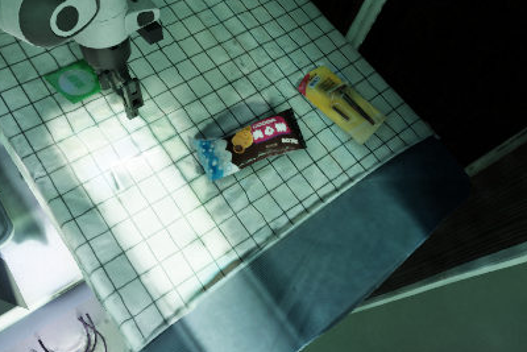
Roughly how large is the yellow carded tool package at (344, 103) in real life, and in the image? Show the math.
True size ≈ 18.9 cm
Endpoints: (309, 72), (375, 131)
Size in the image = √((375 - 309)² + (131 - 72)²) = 89 px
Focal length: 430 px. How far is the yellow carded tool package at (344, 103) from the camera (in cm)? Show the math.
Depth = focal length × true size / size in the image = 430 × 18.9 / 89 = 91.3 cm
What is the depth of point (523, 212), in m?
0.791
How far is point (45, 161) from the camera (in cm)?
75.2
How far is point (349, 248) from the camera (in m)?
0.789
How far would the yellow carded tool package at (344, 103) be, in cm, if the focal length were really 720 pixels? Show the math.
Depth = focal length × true size / size in the image = 720 × 18.9 / 89 = 152.9 cm
